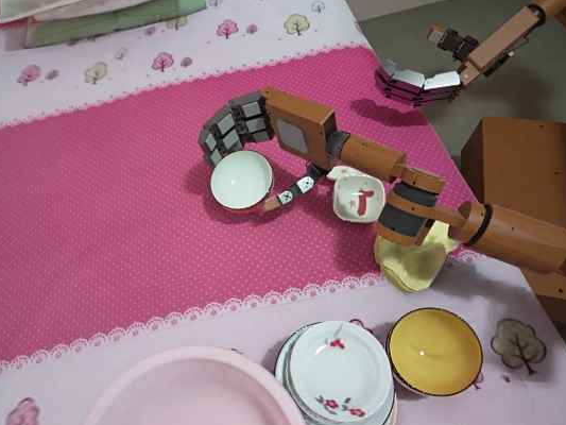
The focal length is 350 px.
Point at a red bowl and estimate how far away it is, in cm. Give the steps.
Pixel: (228, 184)
Edges: (210, 181), (273, 181)
Apparent size = 273 - 210 = 63 px
Real size ~ 13.2 cm
Depth = focal length * real size / apparent size = 350 * 13.2 / 63 = 73.3 cm
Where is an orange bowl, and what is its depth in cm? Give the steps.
Pixel: (430, 364)
Edges: (405, 382), (466, 321)
Apparent size = sqrt((466 - 405)**2 + (382 - 321)**2) = 86 px
Real size ~ 13.0 cm
Depth = focal length * real size / apparent size = 350 * 13.0 / 86 = 52.9 cm
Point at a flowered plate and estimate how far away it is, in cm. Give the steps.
Pixel: (325, 366)
Edges: (306, 405), (374, 337)
Apparent size = sqrt((374 - 306)**2 + (405 - 337)**2) = 96 px
Real size ~ 13.7 cm
Depth = focal length * real size / apparent size = 350 * 13.7 / 96 = 49.9 cm
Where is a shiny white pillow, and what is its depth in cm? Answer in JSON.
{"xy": [18, 1], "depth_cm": 95.5}
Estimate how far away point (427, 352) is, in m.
0.580
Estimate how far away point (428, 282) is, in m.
0.640
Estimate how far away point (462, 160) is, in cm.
119.2
